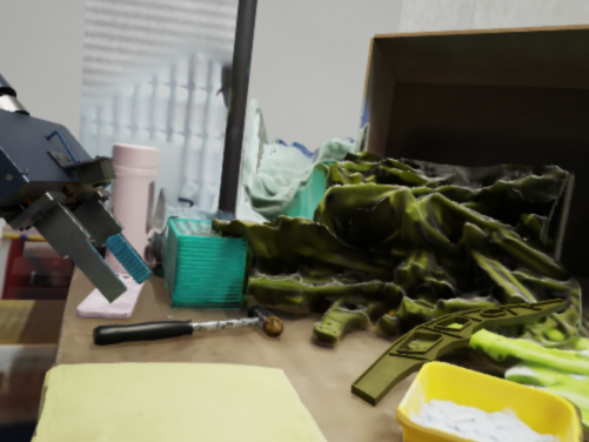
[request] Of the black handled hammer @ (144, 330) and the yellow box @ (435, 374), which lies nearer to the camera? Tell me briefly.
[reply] It's the yellow box.
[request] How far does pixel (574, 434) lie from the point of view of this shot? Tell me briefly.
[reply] The camera is 13.8 inches from pixel (574, 434).
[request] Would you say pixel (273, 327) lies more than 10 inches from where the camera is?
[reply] Yes
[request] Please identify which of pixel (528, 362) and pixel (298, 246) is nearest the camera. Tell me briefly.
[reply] Pixel (528, 362) is nearer the lens.
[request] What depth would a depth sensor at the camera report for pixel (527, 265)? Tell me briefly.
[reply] About 28.7 inches from the camera.
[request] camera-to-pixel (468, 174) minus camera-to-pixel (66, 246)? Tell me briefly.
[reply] Something like 18.4 inches.
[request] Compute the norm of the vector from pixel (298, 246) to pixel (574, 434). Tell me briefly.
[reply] It comes to 16.2 inches.
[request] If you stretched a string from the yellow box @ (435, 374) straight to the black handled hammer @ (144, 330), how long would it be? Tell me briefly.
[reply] My estimate is 11.4 inches.
